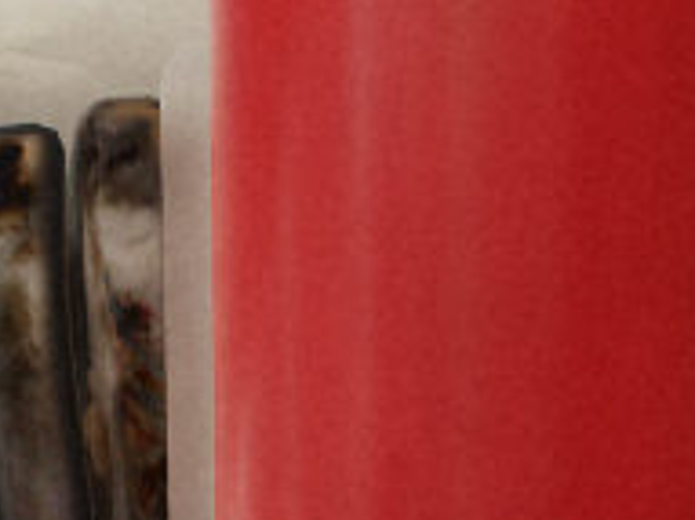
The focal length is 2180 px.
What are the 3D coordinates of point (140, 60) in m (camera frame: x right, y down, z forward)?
(-0.069, -0.067, 0.729)

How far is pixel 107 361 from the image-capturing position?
687 millimetres

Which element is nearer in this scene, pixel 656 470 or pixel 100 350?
pixel 656 470

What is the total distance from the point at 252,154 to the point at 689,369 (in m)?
0.02

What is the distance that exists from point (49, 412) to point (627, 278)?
592 millimetres

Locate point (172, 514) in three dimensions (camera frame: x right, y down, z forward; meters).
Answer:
(-0.048, 0.070, 0.599)

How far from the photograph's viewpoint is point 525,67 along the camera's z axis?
0.306ft

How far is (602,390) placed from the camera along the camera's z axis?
0.10 meters

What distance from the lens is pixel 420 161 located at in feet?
0.31

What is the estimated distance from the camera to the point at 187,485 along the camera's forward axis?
56.2 centimetres

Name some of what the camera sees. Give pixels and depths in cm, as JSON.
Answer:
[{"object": "dark packet", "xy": [1, 180], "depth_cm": 69.5}]

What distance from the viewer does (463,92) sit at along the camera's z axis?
0.09 meters

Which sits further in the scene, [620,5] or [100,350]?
[100,350]

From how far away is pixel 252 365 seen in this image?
0.331 ft

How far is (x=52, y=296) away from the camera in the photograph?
0.69m

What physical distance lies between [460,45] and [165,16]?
0.61m
